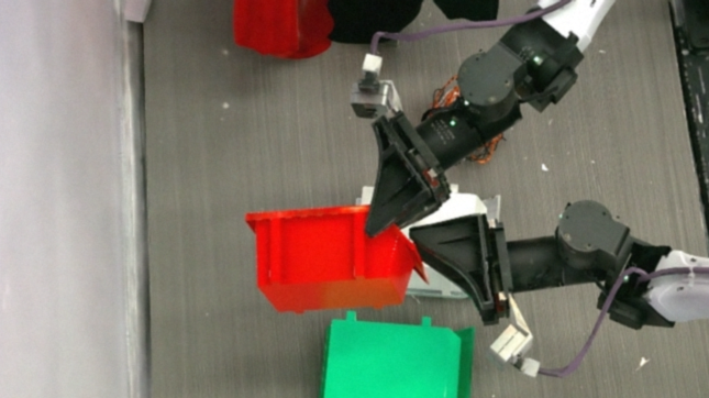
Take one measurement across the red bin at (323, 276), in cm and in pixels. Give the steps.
True span ~ 17.1 cm
Edges: (257, 264), (418, 253)
Span in pixels = sqrt((418 - 257)**2 + (264 - 253)**2) = 161 px
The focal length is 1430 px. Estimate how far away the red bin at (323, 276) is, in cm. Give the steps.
Depth = focal length * true span / span in pixels = 1430 * 17.1 / 161 = 151.9 cm
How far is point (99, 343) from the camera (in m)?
1.595
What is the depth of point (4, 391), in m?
1.159
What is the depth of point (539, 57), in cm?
148.9
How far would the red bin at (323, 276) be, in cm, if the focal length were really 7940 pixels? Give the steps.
Depth = focal length * true span / span in pixels = 7940 * 17.1 / 161 = 843.3 cm
